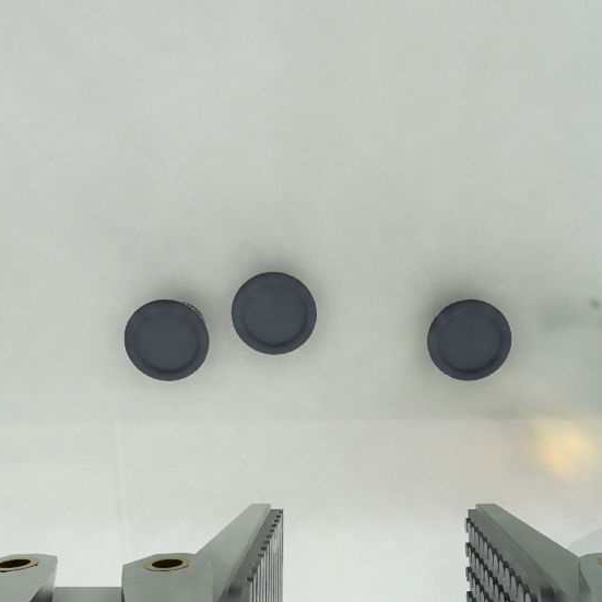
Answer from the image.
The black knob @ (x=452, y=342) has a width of 2.5 centimeters.
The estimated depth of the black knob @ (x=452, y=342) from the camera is 18.6 centimeters.
